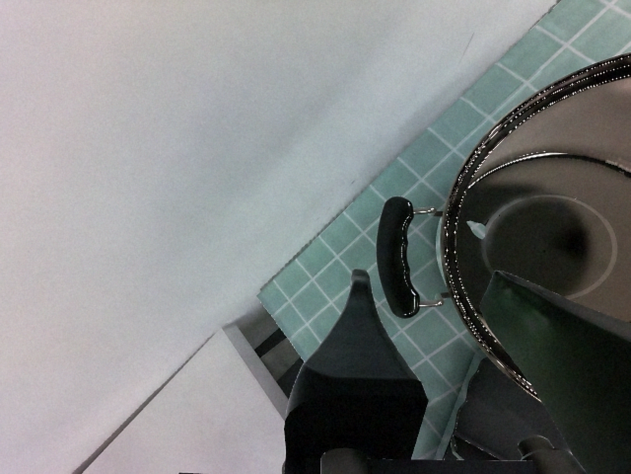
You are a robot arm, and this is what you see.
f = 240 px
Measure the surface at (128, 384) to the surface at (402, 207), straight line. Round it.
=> 40 cm
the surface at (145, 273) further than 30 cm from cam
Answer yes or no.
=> no
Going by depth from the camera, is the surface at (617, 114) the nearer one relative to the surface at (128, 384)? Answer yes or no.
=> yes
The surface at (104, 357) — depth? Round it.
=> 21 cm
